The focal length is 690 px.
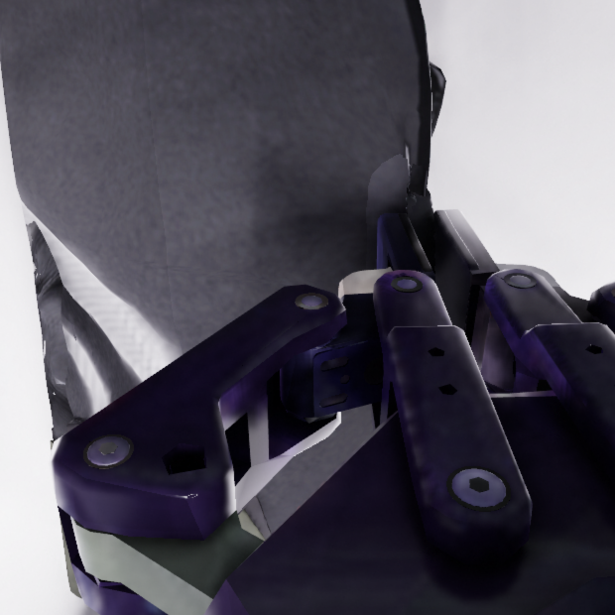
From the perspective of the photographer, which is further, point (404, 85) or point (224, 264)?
point (224, 264)

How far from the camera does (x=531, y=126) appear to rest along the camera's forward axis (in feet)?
0.803

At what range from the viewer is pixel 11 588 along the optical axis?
0.264m

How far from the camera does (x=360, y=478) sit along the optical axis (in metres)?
0.088

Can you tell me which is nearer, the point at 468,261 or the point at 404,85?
the point at 468,261

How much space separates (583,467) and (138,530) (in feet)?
0.187

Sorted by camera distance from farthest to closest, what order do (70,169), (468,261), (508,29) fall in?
(508,29) → (70,169) → (468,261)

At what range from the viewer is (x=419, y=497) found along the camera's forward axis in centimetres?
8.1

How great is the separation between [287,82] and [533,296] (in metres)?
0.086

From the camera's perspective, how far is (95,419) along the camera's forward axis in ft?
0.308

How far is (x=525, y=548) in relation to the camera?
7.7 centimetres

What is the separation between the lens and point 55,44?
20.7 centimetres

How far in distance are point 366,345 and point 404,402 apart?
0.032 m

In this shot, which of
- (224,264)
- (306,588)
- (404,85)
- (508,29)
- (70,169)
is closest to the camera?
(306,588)

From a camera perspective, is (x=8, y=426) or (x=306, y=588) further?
(x=8, y=426)

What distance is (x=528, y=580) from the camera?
74 millimetres

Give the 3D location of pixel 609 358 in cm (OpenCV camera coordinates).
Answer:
(4.3, 0.7, 9.9)

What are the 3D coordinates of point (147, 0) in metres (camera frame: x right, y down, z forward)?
(-0.042, -0.080, 0.180)

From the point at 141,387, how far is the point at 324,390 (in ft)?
0.120

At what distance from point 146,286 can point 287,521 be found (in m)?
0.129

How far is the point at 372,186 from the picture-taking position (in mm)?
175

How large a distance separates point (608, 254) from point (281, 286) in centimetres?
13.6

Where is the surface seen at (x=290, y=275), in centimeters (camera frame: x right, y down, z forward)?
(-0.5, -0.9, 18.5)
